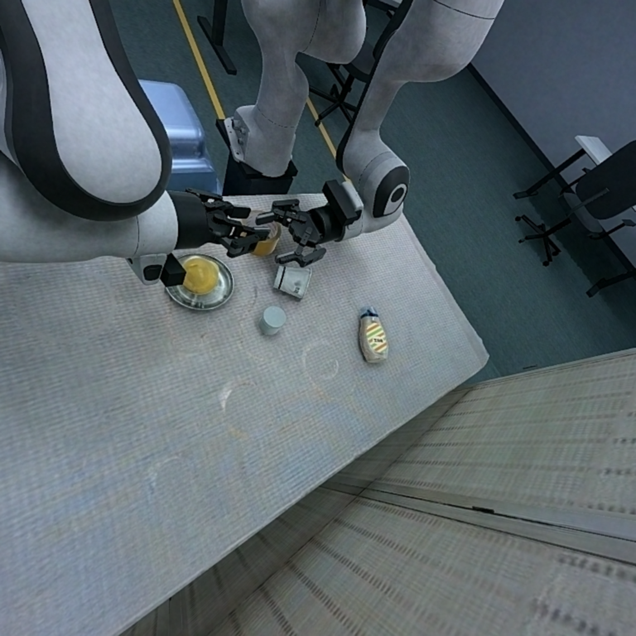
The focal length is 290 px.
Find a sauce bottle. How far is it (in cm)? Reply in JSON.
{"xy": [375, 346], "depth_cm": 70.2}
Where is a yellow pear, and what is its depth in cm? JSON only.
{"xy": [196, 274], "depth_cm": 55.3}
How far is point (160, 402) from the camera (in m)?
0.51
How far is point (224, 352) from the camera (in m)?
0.59
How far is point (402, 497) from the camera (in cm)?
60.4
